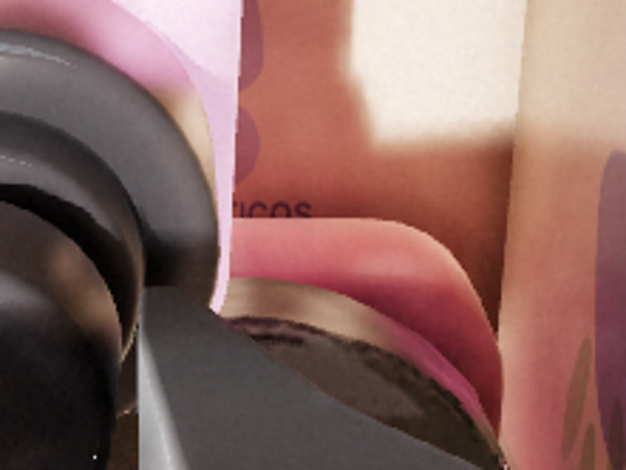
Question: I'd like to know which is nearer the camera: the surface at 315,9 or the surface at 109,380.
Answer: The surface at 109,380.

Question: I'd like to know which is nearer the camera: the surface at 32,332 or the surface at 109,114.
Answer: The surface at 32,332.

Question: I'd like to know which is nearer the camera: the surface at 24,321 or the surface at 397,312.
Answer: The surface at 24,321.

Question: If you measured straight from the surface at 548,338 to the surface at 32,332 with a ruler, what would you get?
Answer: About 17.1 centimetres.

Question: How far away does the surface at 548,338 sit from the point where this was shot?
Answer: About 23.3 centimetres.

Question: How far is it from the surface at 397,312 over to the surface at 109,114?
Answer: About 13.4 centimetres.

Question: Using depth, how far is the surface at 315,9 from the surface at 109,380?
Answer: About 18.5 centimetres.

